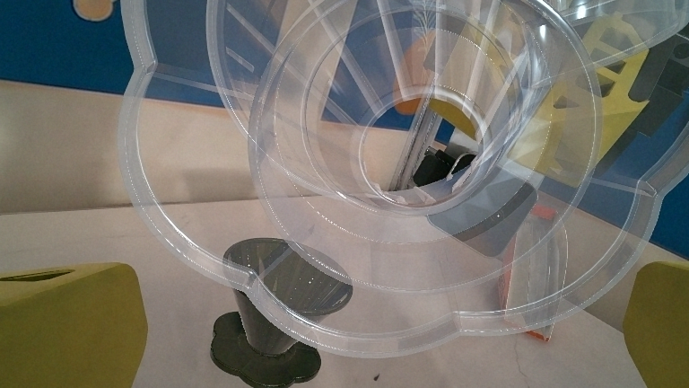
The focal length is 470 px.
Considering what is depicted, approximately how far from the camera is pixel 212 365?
14.68 inches

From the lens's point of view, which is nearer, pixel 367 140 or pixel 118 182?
pixel 118 182

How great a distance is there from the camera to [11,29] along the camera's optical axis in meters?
0.42

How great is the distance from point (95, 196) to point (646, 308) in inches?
23.16

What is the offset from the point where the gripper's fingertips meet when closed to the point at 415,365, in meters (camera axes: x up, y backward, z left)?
(-0.151, -0.381, -0.062)

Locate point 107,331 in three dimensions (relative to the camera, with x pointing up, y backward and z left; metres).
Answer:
(-0.018, -0.060, 0.031)

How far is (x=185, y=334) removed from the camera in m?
0.40

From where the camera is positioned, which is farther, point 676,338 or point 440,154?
point 440,154

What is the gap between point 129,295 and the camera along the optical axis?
0.07m

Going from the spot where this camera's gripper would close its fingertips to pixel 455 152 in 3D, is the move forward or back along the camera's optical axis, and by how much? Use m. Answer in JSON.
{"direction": "forward", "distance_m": 0.177}

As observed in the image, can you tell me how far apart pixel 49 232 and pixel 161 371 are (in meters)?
0.22

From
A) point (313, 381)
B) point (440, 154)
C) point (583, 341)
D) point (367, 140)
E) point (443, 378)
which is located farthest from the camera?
point (367, 140)

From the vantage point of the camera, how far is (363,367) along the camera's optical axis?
42.7 centimetres

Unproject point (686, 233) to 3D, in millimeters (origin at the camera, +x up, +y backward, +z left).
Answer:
(-57, -669, -491)

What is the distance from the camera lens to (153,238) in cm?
51.9

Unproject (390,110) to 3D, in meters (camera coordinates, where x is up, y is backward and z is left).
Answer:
(0.154, -0.867, -0.086)

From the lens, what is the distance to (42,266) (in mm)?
419

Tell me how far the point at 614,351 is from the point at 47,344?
70.7cm

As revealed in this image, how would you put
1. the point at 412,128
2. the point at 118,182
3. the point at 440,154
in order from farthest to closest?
the point at 412,128, the point at 118,182, the point at 440,154

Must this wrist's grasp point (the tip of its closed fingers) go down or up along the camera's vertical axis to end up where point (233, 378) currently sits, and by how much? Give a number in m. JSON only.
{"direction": "down", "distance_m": 0.130}

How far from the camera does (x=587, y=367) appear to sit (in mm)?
551

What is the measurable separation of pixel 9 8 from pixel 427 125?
0.68 meters

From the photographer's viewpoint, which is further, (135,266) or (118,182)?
(118,182)

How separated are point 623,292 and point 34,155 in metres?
0.82

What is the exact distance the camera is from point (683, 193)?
0.67m

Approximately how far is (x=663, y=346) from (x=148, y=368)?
36.1cm

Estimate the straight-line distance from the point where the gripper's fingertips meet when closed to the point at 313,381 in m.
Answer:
0.35
